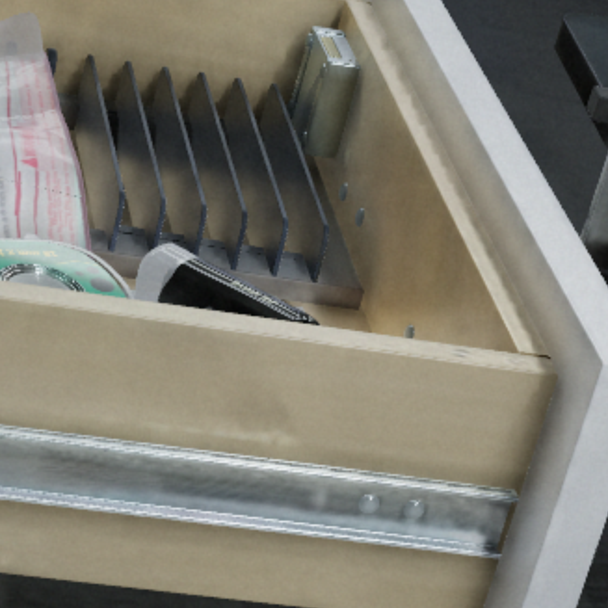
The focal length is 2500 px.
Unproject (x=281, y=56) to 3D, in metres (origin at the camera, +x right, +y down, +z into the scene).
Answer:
(-0.010, -0.111, 1.122)

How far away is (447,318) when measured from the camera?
0.912m

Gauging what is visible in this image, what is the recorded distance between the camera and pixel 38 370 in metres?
0.794

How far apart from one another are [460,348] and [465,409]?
0.80 inches

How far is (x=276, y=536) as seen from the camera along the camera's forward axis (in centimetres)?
83.9

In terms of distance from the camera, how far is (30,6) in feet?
3.582

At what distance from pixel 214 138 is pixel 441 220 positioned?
0.162 metres

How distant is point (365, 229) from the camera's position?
1.032m

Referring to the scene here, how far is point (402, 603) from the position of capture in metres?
0.860

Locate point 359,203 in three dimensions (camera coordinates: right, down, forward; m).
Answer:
(0.023, -0.042, 1.046)

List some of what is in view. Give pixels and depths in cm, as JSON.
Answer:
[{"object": "black slotted organizer", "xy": [270, 179], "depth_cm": 102.7}]

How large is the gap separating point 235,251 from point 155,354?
20.1 cm

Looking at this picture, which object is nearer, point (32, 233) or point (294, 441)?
point (294, 441)

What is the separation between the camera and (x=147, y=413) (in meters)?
0.808

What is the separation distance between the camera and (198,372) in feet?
2.637

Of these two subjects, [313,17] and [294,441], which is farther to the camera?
[313,17]

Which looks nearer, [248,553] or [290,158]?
[248,553]

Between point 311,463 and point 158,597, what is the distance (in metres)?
1.298
